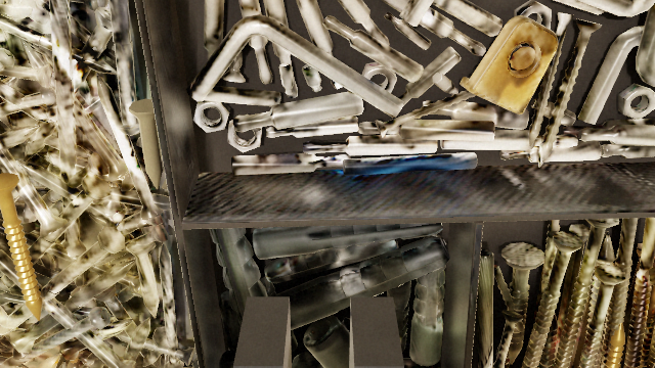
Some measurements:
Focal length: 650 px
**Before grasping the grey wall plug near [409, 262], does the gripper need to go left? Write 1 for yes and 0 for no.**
0

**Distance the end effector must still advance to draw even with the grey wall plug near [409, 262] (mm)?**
31

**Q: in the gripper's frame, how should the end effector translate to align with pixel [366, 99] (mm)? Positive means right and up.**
9, 31

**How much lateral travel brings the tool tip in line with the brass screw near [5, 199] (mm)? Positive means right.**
-63

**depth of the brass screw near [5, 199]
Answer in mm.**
129

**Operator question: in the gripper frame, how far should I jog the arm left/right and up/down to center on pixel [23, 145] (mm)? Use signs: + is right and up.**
-63, 20

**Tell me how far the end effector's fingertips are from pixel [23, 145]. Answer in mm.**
75

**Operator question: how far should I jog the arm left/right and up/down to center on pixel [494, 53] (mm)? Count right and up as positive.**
33, 41

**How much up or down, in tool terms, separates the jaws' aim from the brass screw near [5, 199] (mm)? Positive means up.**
13

